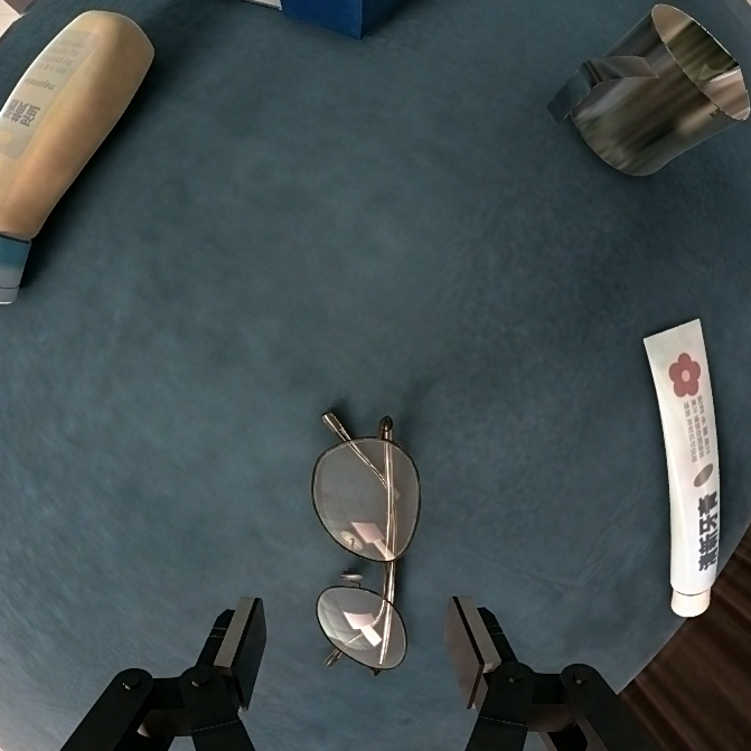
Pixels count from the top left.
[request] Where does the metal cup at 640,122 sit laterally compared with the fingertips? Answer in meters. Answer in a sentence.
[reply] The left/right gap between the gripper fingers and the metal cup at 640,122 measures 0.125m right.
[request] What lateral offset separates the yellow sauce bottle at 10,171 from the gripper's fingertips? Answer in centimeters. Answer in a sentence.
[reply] The lateral move that lines the hand up with the yellow sauce bottle at 10,171 is 15.3cm left.
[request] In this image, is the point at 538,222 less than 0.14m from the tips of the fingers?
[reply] no
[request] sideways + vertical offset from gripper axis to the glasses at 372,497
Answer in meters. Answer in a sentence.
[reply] The in-plane displacement from the gripper axis to the glasses at 372,497 amounts to 0.007m right and 0.037m up.
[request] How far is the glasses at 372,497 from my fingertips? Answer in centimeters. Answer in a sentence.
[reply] The glasses at 372,497 is located 4.7cm from the end effector's fingertips.
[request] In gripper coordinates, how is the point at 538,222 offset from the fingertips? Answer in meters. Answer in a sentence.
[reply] Measured from the fingertips in the end effector's frame, the point at 538,222 lies 0.085m right, 0.153m up and 0.051m forward.
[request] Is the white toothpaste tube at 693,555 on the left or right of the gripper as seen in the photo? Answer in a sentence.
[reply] Relative to my fingers, the white toothpaste tube at 693,555 is on my right.
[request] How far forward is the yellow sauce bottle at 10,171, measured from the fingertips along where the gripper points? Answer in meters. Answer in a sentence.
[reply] Ignoring sideways offset, the yellow sauce bottle at 10,171 is ahead of the fingertips along the gripper's axis by 0.010m.
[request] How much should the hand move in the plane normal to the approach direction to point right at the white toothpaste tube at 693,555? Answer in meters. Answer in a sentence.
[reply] The sideways and vertical offset from the gripper's axis to the white toothpaste tube at 693,555 is 0.200m right and 0.017m down.
